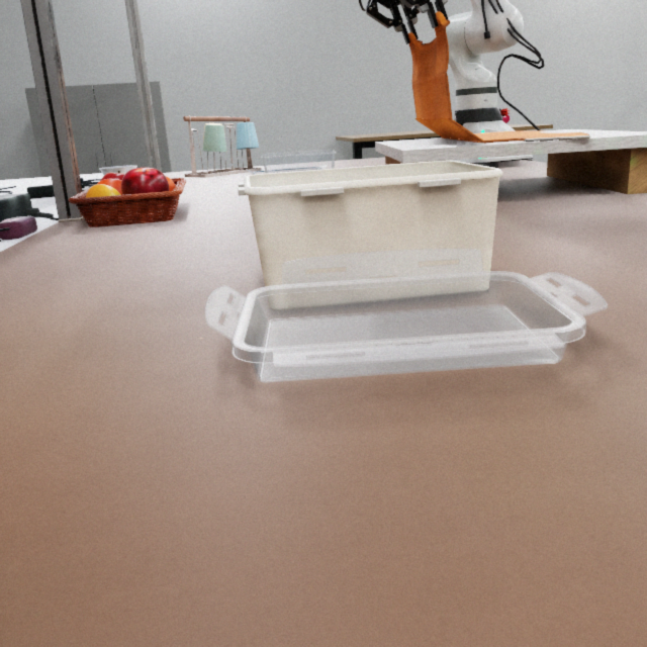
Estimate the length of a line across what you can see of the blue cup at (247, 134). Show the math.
True span ~ 7.9 cm
Edge pixels: (247, 122), (247, 147)
Span in pixels = 147 - 122 = 25 px
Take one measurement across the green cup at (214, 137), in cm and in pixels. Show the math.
True span ~ 7.9 cm
Edge pixels: (214, 125), (214, 151)
Span in pixels = 151 - 125 = 26 px
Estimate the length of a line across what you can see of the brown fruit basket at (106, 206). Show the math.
True span ~ 16.5 cm
Edge pixels: (80, 209), (178, 198)
Span in pixels = sqrt((178 - 80)**2 + (209 - 198)**2) = 99 px
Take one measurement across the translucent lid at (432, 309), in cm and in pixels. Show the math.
True span ~ 26.2 cm
Edge pixels: (207, 324), (603, 298)
Span in pixels = sqrt((603 - 207)**2 + (324 - 298)**2) = 397 px
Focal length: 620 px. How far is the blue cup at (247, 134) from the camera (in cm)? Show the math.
Distance from the camera = focal length * true span / span in pixels = 620 * 7.9 / 25 = 195.9 cm
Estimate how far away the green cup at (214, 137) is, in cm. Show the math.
Distance from the camera = focal length * true span / span in pixels = 620 * 7.9 / 26 = 188.4 cm
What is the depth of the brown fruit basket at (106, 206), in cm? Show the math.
Distance from the camera = focal length * true span / span in pixels = 620 * 16.5 / 99 = 103.3 cm
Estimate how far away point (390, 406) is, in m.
0.350
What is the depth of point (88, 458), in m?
0.315
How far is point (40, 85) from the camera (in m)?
1.090
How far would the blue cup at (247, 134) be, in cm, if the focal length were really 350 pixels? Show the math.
Distance from the camera = focal length * true span / span in pixels = 350 * 7.9 / 25 = 110.6 cm
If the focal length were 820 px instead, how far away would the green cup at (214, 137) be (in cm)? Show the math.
Distance from the camera = focal length * true span / span in pixels = 820 * 7.9 / 26 = 249.2 cm
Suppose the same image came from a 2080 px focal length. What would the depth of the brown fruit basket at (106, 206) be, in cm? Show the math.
Distance from the camera = focal length * true span / span in pixels = 2080 * 16.5 / 99 = 346.7 cm
